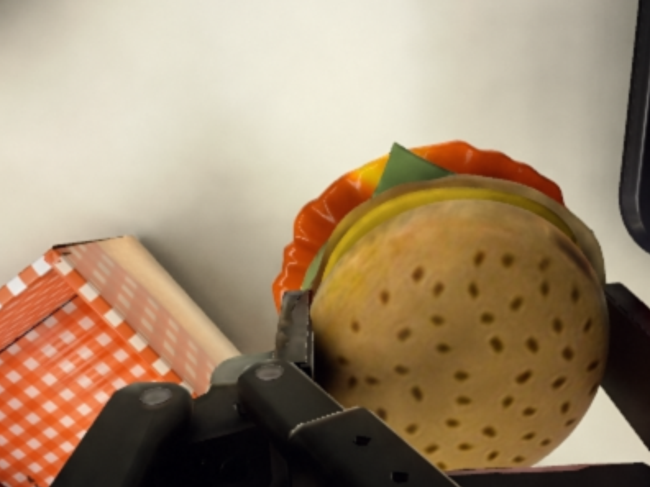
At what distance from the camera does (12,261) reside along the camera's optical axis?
1.012 ft

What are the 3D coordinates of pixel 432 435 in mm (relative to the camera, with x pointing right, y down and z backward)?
(21, 38, -139)

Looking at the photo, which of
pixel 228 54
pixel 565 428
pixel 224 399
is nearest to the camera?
pixel 224 399

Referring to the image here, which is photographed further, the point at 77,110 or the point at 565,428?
the point at 77,110

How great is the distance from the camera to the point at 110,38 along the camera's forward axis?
27.8 centimetres

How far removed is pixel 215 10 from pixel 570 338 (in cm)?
19.9

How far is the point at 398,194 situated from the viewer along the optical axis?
15.4 centimetres

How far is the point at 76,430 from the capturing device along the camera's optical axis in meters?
0.324

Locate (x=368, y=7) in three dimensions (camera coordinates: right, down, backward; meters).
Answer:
(0.017, -0.093, -0.277)

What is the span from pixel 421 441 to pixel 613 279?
212 millimetres

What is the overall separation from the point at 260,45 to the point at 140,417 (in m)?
0.202

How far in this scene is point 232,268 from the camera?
312 mm

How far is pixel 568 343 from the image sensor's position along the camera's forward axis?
0.135 metres

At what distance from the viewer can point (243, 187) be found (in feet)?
0.984

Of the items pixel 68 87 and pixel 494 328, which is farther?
pixel 68 87

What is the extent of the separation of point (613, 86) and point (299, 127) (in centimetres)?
13.1

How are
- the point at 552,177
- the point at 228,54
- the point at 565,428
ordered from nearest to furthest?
1. the point at 565,428
2. the point at 228,54
3. the point at 552,177

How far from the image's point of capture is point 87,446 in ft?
0.333

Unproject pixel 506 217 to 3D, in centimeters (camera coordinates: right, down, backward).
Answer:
(3.6, -0.5, -13.7)

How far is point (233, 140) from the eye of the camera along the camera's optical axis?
0.961 ft

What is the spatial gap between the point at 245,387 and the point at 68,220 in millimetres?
212

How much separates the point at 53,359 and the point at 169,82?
13.0 cm
